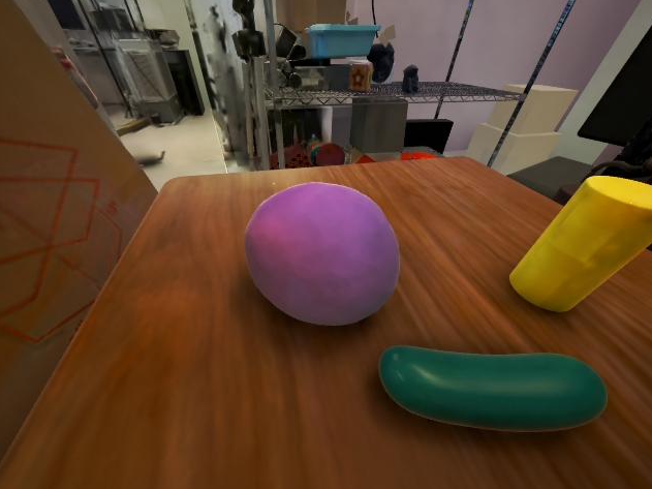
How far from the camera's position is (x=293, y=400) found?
3.35 inches

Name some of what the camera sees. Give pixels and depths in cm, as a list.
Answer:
- green cucumber toy (521, 404): 6.9 cm
- yellow cylinder (588, 251): 9.5 cm
- purple ball toy (316, 233): 7.6 cm

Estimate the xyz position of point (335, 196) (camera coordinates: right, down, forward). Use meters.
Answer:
(0.004, -0.018, 0.087)

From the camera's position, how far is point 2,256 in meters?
0.11

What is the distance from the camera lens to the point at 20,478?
69mm

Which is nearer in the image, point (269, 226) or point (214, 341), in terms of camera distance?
point (269, 226)

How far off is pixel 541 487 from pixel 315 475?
69mm

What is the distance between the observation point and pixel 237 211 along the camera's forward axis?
17.9cm

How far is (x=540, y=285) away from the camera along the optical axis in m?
0.11

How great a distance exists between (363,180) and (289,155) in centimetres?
128.2

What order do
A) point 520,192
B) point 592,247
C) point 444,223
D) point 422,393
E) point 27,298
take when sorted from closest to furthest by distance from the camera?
point 422,393
point 592,247
point 27,298
point 444,223
point 520,192

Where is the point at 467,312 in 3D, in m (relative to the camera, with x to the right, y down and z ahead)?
(0.071, 0.034, 0.116)

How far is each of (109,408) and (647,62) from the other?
1.57m

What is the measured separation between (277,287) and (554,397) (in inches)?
3.66

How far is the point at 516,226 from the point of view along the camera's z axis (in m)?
0.17

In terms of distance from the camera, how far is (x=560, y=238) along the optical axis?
4.04 inches

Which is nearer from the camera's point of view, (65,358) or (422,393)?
(422,393)

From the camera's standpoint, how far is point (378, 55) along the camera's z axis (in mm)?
1012
